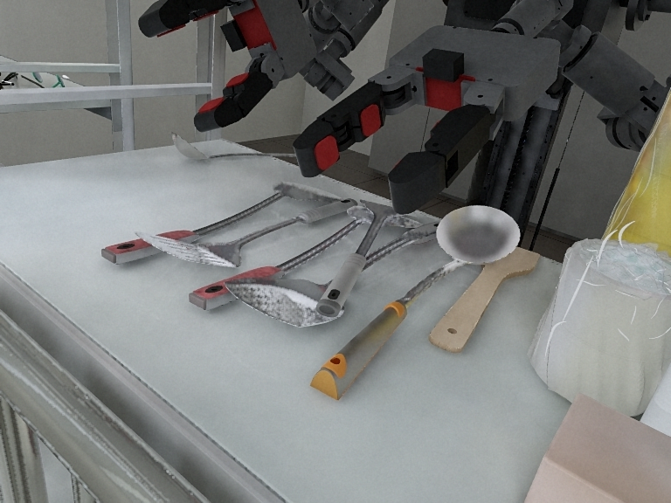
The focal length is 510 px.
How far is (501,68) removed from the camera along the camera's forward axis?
565mm

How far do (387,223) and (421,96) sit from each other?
16.1 centimetres

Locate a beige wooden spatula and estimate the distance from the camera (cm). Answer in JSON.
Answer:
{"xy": [447, 333], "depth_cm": 44.5}

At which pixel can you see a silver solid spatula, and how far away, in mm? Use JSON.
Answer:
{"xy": [296, 189], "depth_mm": 680}

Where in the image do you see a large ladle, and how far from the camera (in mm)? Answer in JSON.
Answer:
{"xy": [484, 234], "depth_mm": 618}

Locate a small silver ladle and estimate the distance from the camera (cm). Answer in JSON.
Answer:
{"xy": [183, 144], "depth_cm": 77.9}

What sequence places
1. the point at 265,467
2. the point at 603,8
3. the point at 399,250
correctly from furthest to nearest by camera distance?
the point at 603,8, the point at 399,250, the point at 265,467

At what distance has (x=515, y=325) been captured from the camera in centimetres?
48.6

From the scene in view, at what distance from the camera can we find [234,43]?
773 millimetres

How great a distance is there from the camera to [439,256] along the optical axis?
23.88 inches

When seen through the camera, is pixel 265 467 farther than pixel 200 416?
No

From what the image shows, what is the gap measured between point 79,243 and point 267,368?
26.8 cm

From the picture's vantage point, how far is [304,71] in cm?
119.5

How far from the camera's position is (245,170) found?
804mm

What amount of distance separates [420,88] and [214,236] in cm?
30.1

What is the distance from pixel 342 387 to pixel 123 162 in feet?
1.841

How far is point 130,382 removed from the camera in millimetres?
348

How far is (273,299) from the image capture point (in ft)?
1.432

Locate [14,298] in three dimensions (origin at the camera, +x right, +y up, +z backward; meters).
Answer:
(-0.278, -0.040, -0.438)

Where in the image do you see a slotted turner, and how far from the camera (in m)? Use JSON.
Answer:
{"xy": [337, 292], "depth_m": 0.445}

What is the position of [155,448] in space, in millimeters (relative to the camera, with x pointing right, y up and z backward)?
(-122, -134, -344)

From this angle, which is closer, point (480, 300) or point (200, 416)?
point (200, 416)
